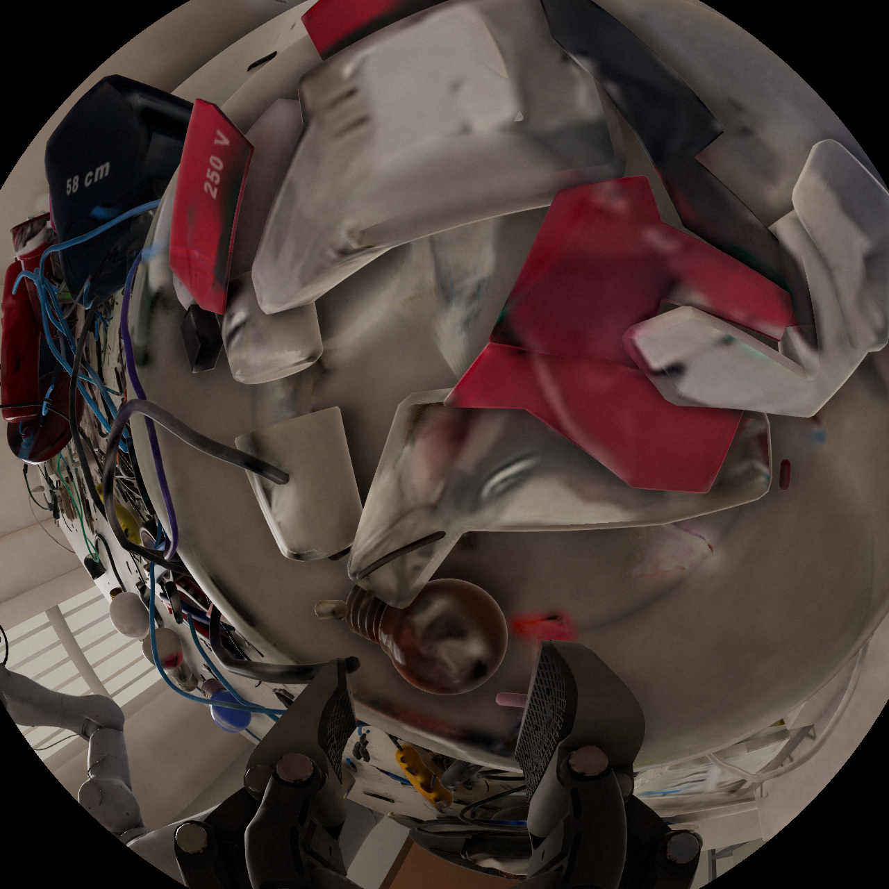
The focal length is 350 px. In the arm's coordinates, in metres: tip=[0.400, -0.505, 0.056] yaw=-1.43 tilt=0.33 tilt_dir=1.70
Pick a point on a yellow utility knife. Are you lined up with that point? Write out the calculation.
Yellow utility knife: at (421, 781)
Going straight down, the gripper lands at: (471, 601)
Offset right in the picture: about -0.025 m
Offset up in the picture: about -0.177 m
Picture right, in the arm's axes = (cos(yaw), sin(yaw)) = (cos(-1.43), sin(-1.43)) = (0.140, -0.990)
Picture up, in the arm's axes = (-sin(yaw), cos(yaw)) = (0.990, 0.140)
Move = offset right * picture right + offset up * picture up = -0.025 * (0.140, -0.990) + (-0.177) * (0.990, 0.140) = (-0.179, 0.000) m
Goal = tip + move = (0.400, -0.505) + (-0.179, 0.000) = (0.221, -0.505) m
Distance to move = sqrt((-0.179)^2 + 0.000^2) = 0.179 m
Lined up (within 0.02 m)? 0.179 >= 0.02, so no
